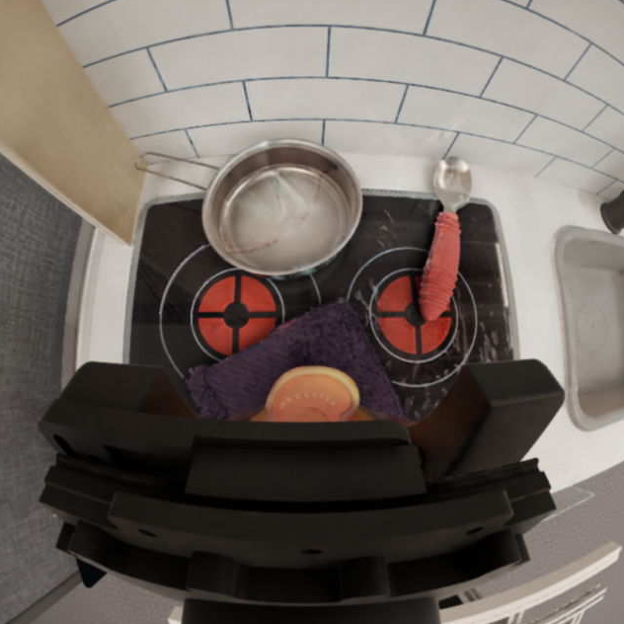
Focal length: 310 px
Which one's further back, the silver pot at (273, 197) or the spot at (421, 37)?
The silver pot at (273, 197)
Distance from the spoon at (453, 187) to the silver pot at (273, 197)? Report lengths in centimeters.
13.6 centimetres
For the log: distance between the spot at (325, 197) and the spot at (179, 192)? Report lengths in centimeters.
11.2 centimetres
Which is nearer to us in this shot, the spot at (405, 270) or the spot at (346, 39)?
The spot at (346, 39)
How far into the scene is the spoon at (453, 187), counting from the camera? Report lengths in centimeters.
21.0 centimetres
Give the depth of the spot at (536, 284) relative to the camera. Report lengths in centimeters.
20.3 centimetres
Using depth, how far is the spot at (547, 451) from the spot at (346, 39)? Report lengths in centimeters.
30.6 centimetres
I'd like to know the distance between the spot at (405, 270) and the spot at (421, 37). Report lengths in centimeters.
14.5 centimetres
